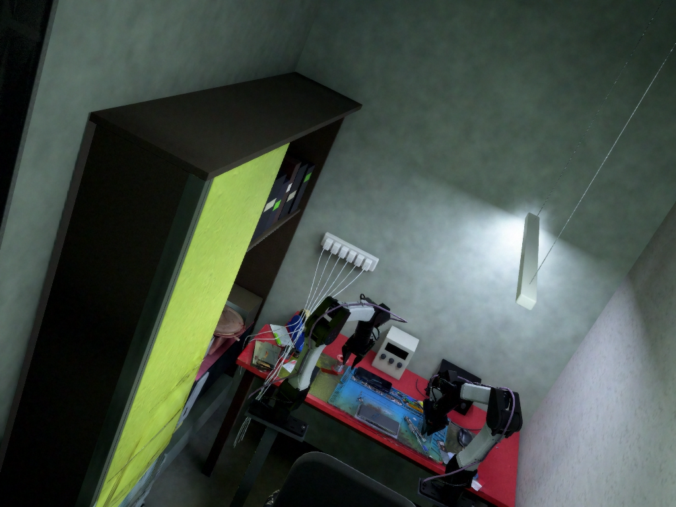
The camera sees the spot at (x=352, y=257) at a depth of 2.81 m.
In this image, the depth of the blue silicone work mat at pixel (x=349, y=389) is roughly 2.66 m.
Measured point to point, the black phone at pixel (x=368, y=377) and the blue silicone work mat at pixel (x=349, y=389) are 0.12 m apart.
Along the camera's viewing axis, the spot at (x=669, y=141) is 2.43 m out.
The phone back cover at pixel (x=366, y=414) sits 2.53 m from the camera.
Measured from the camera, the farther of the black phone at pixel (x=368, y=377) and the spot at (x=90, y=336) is the black phone at pixel (x=368, y=377).
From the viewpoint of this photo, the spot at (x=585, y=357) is 2.58 m away.
